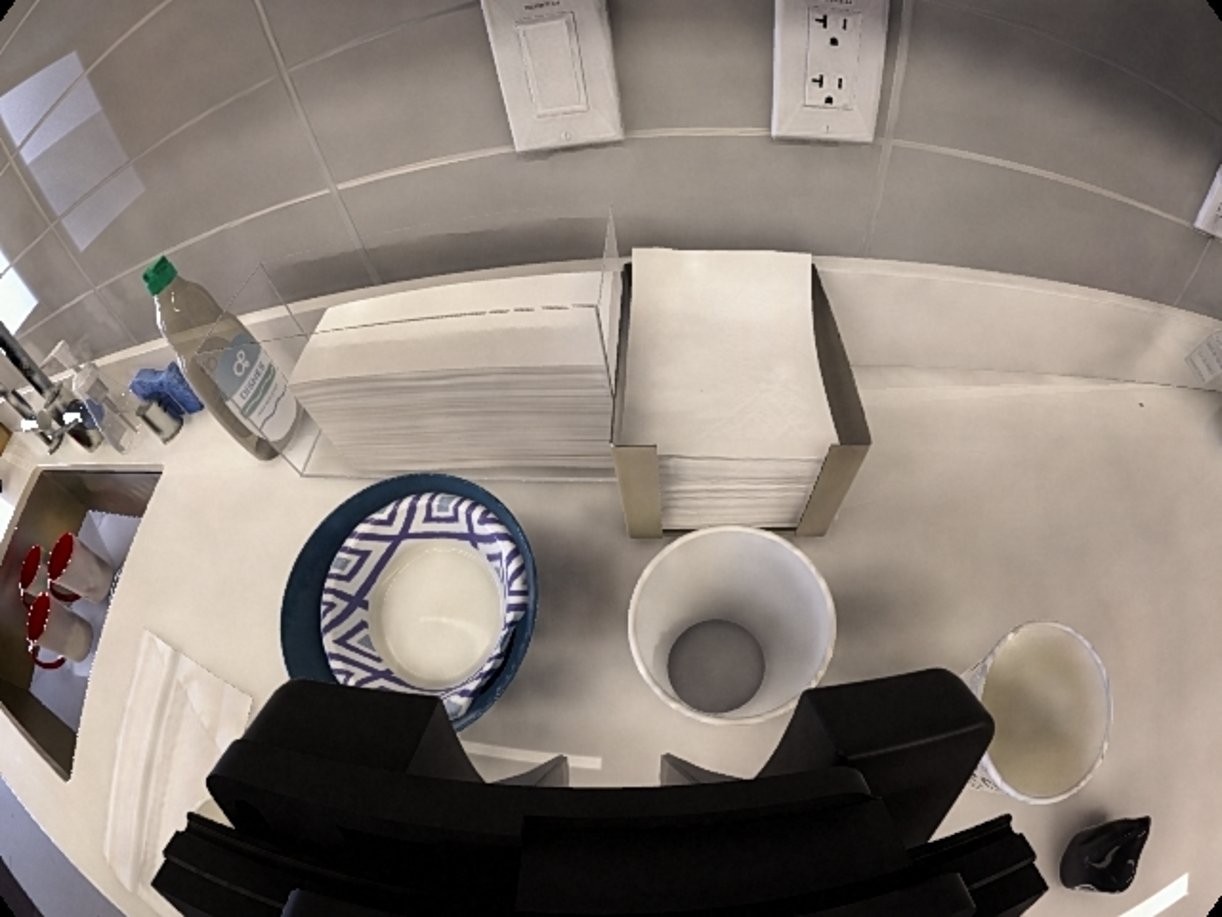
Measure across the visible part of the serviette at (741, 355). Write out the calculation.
Real size ≈ 12.5 cm
Edge pixels: (626, 353), (817, 357)
Size in pixels = √((817 - 626)² + (357 - 353)²) = 191 px
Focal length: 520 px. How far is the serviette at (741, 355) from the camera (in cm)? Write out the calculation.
Depth = focal length · real size / size in pixels = 520 · 12.5 / 191 = 34.0 cm
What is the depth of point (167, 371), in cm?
44.6
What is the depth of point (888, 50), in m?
0.213
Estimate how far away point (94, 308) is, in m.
0.395
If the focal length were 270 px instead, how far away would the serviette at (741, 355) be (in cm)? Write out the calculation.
Depth = focal length · real size / size in pixels = 270 · 12.5 / 191 = 17.7 cm
